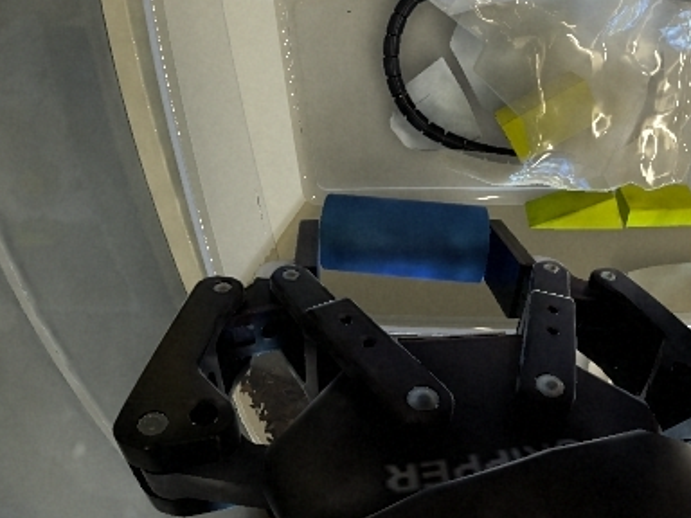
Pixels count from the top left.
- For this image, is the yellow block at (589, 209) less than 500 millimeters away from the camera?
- yep
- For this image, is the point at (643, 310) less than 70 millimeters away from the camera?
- nope
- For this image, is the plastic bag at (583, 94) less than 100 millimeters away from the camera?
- nope
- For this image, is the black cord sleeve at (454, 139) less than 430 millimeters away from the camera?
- yep
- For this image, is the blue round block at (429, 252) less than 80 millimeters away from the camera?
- nope
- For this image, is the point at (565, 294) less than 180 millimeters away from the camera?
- yep
